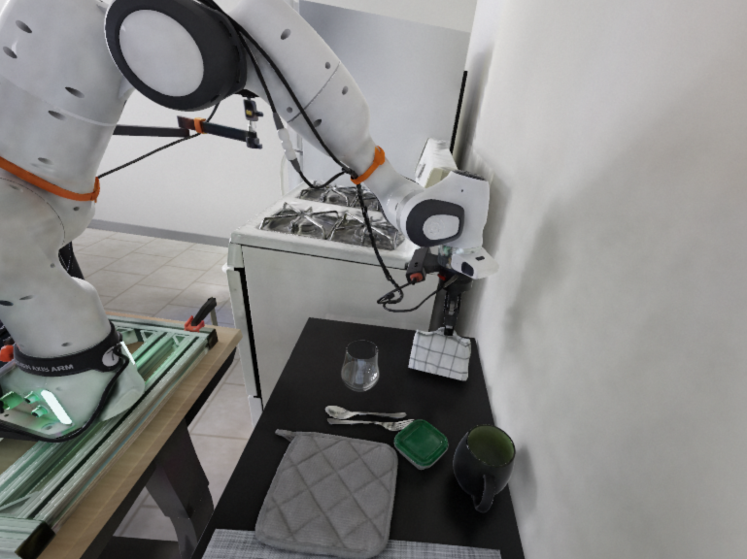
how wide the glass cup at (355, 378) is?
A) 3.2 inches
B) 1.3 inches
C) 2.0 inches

A

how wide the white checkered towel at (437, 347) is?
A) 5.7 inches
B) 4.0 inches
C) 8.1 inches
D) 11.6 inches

B

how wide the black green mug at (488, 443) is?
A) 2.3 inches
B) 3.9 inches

B

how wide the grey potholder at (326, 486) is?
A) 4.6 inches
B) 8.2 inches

B

